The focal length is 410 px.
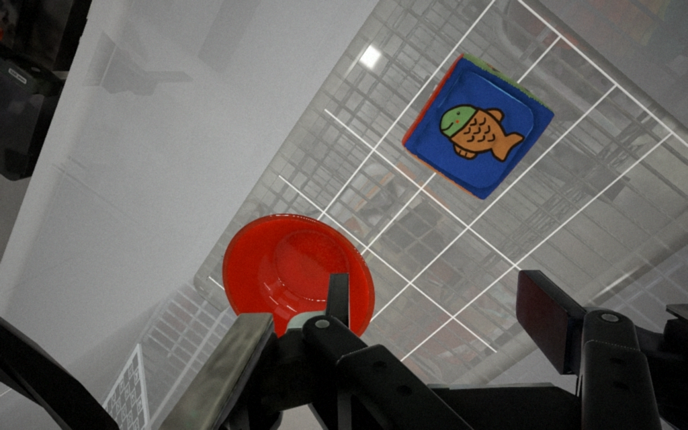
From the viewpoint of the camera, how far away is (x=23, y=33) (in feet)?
1.31

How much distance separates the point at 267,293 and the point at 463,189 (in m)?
0.26

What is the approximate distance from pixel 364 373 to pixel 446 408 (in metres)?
0.02

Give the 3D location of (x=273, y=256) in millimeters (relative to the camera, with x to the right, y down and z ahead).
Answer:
(-80, 47, 458)

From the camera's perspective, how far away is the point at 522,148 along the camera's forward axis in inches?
11.21

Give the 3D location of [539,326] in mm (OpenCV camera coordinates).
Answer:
(68, 39, 143)

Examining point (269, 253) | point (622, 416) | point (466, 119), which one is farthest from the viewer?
point (269, 253)

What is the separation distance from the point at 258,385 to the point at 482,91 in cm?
24.0

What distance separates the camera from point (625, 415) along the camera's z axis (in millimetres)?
74

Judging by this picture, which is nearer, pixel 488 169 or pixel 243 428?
pixel 243 428

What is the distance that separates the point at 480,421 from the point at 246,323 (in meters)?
0.06

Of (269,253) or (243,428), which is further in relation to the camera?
(269,253)

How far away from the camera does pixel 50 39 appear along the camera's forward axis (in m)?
0.40

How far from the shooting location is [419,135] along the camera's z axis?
0.30 m

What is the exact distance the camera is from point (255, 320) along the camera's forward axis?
0.363ft

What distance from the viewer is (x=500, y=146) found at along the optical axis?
0.926 feet

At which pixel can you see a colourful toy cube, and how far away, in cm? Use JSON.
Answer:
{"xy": [474, 127], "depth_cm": 28.5}

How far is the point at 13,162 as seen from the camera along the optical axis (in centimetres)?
46.9
